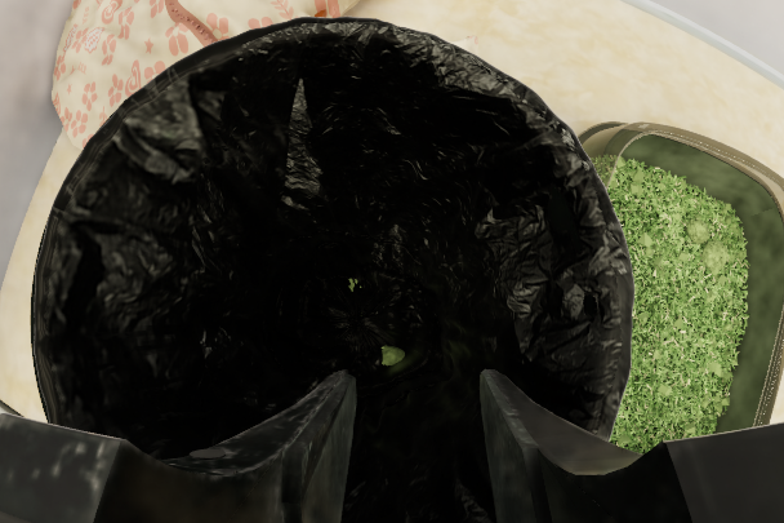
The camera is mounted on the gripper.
1. How far do I need to slide sideways to line up with the litter box located at [757, 393]?
My estimate is 12.6 inches to the right.
2. Side of point [464, 131] with respect to the end effector: left or right?
Right, judging by the image.
3. What distance along the pointing axis separates the jaws from the litter box located at [757, 393]?
4.3 inches along the approach axis.
4. 7.9 inches forward along the gripper axis — would that still leave it short of point [248, 355]? True or false?
False.
